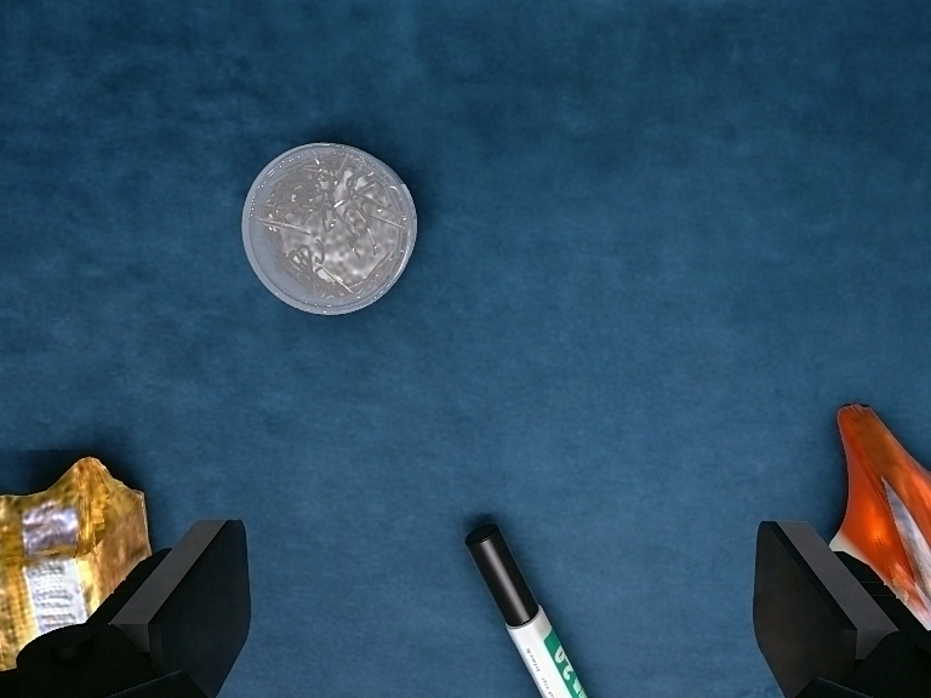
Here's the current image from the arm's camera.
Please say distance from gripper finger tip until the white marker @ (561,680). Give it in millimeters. 219
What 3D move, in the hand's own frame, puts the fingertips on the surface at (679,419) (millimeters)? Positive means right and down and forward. +69, +31, +189
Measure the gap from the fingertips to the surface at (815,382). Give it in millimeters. 224
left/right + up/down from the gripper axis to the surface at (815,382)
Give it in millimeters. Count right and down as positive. +120, +15
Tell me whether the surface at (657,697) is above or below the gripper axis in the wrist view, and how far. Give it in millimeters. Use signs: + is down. +150
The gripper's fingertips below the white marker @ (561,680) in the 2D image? no
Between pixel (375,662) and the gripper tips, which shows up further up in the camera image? the gripper tips
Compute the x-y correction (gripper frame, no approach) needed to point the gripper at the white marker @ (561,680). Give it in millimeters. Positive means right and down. +25, +133
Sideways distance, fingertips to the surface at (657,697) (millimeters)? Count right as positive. +66
